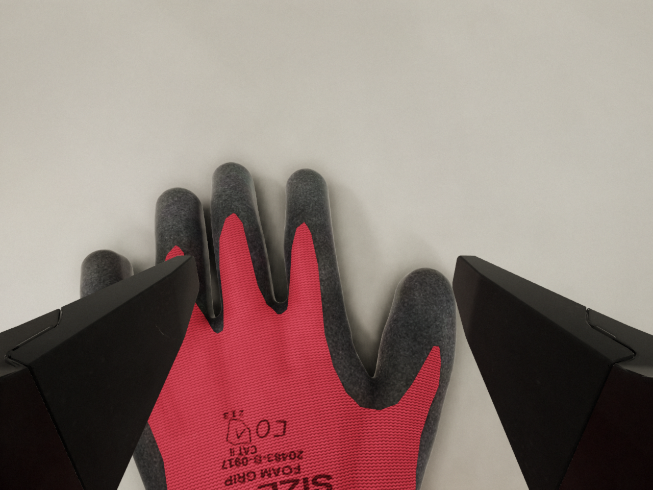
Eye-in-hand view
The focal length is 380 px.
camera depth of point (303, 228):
6.4 inches
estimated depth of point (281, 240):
7.8 inches
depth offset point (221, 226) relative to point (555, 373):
3.9 inches
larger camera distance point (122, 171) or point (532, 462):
Point (122, 171)
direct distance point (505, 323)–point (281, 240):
5.3 inches
